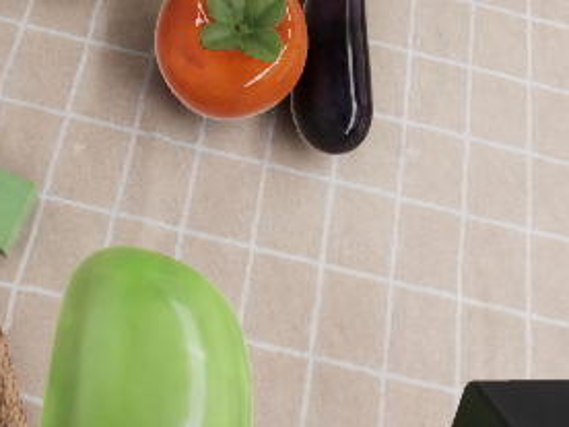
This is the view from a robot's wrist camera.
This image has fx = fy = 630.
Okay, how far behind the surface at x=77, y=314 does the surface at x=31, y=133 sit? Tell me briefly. Something like 19.0 cm.
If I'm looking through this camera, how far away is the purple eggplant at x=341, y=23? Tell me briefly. It's roughly 35.2 cm from the lens.
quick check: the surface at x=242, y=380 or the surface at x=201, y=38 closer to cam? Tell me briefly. The surface at x=242, y=380 is nearer.
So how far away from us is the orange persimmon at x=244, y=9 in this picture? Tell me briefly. It's about 31.7 cm away.
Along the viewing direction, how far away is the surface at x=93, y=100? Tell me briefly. Depth: 33.7 cm.
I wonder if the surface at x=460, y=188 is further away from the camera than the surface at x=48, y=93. Yes
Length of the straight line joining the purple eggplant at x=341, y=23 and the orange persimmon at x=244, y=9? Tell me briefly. 6.1 cm
